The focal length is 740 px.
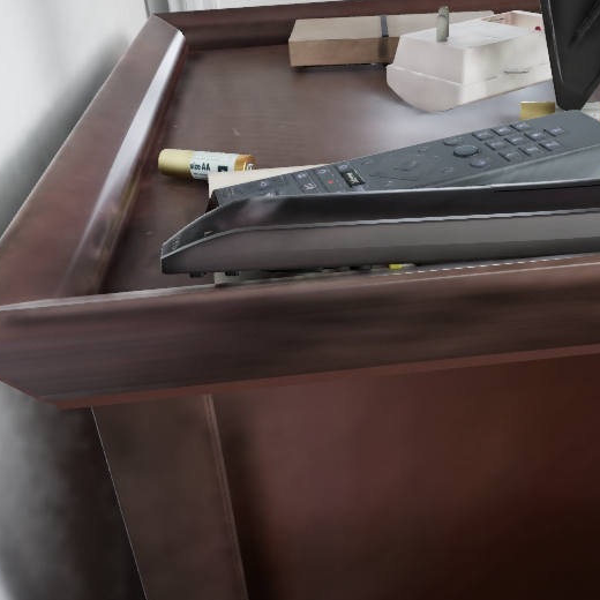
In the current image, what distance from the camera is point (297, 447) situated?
296 millimetres

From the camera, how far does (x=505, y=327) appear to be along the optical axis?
0.802ft

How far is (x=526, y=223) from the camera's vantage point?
0.756 feet

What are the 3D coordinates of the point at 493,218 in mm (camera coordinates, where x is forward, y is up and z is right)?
(231, 26, 61)

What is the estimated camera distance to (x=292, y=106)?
1.587ft

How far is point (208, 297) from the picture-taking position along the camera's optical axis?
22.3cm

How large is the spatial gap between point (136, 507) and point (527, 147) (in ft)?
0.70

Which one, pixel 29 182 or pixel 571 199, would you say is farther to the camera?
pixel 29 182

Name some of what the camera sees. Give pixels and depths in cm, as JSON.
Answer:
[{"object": "white box", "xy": [419, 73], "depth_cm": 45.0}, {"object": "battery", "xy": [175, 163], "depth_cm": 38.0}]

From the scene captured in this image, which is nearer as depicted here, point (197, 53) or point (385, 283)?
point (385, 283)

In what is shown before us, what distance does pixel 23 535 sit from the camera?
0.37 metres

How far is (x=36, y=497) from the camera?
389mm

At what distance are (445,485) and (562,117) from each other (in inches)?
6.75

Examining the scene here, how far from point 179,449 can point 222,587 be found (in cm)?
7.9

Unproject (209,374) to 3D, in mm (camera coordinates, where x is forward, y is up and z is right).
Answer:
(254, -25, -30)

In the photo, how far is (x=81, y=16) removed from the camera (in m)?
0.56

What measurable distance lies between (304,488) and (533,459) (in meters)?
0.10

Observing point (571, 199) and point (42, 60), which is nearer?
point (571, 199)
